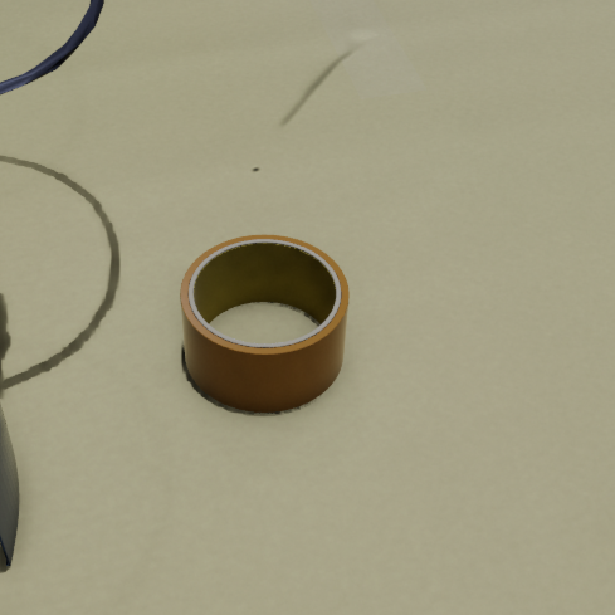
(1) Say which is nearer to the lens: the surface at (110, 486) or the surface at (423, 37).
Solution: the surface at (110, 486)
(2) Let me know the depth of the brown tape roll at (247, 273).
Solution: 23 inches
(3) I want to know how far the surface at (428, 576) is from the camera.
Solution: 19 inches
